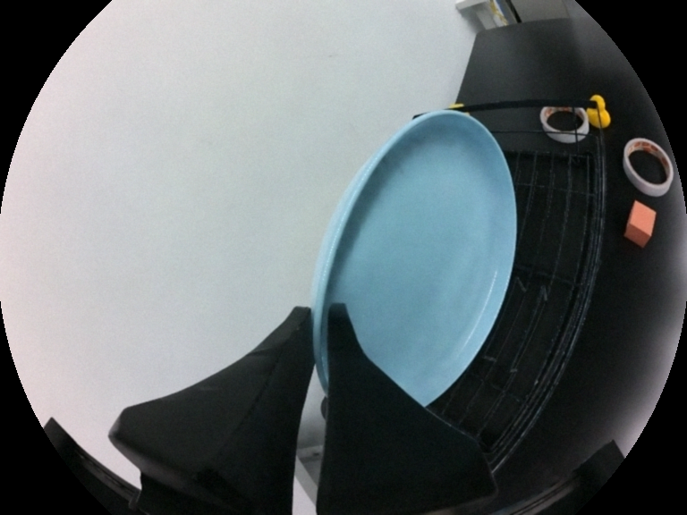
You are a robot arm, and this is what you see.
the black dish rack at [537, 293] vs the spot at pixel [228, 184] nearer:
the black dish rack at [537, 293]
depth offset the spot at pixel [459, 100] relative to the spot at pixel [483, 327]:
264 millimeters
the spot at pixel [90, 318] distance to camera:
211 millimeters
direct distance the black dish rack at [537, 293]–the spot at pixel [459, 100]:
474 millimeters
